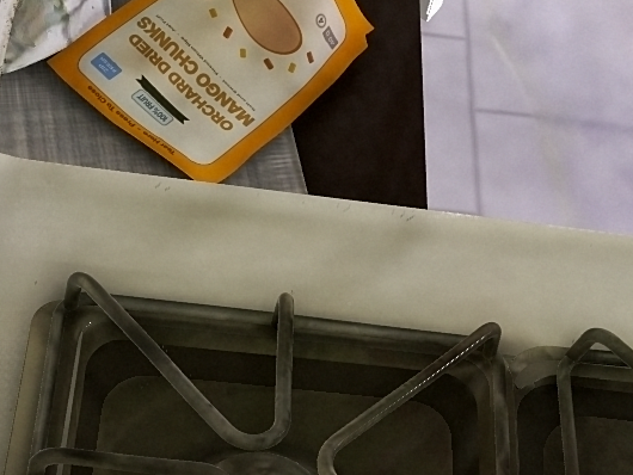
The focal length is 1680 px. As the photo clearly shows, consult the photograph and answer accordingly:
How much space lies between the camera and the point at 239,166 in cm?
107.8

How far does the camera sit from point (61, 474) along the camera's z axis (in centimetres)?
75.3

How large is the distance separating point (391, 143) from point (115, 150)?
186 mm

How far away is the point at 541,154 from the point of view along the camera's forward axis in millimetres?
2158

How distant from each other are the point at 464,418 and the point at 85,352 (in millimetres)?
186

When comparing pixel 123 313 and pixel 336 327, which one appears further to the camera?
pixel 336 327

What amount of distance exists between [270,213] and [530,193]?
51.31 inches

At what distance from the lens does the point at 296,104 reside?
3.672ft

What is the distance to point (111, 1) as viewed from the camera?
115.8cm

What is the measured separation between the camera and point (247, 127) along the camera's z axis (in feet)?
3.616

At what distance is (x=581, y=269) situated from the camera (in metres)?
0.858

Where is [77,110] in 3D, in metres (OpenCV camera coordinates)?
(-0.155, -0.082, 1.093)

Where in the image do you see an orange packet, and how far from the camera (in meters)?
[257,72], 1.120 meters

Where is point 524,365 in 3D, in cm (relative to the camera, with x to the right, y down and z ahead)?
(10.3, 6.3, 82.7)

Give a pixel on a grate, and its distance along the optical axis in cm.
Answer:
[582,353], 82.0 cm

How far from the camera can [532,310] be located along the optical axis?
0.849m

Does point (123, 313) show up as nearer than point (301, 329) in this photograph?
Yes

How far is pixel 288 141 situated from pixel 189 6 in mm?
112
